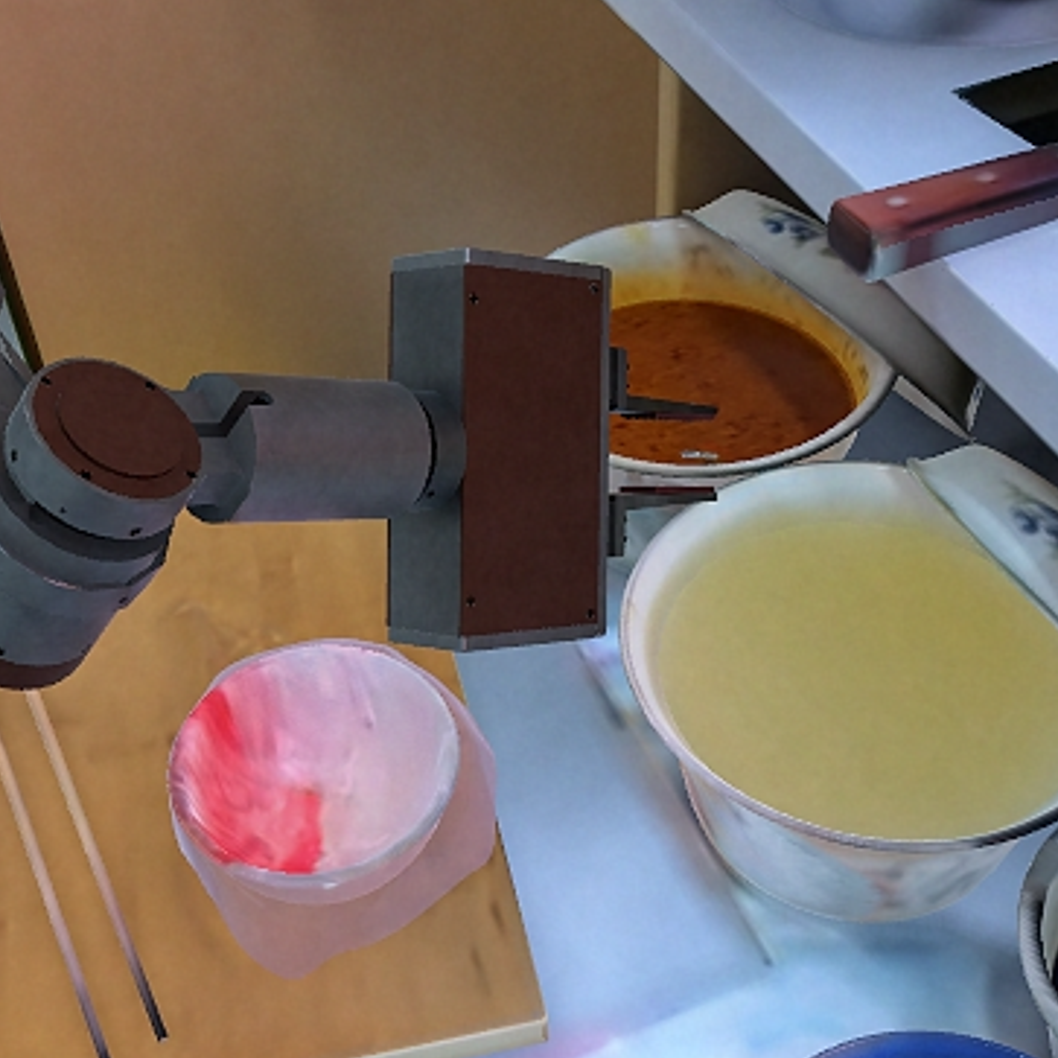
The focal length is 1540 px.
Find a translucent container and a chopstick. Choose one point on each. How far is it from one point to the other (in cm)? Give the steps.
Translucent container: at (266, 817), depth ~ 73.9 cm
Chopstick: at (30, 846), depth ~ 75.6 cm
Offset in the image plane ~ 11.9 cm
Depth offset = 75.6 - 73.9 = 1.7 cm
Total distance = sqrt(offset in the image plane**2 + depth offset**2) = sqrt(11.9**2 + 1.7**2) = 12.0 cm
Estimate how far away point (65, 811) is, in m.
0.776
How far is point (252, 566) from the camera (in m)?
0.889
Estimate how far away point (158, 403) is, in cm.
50.8
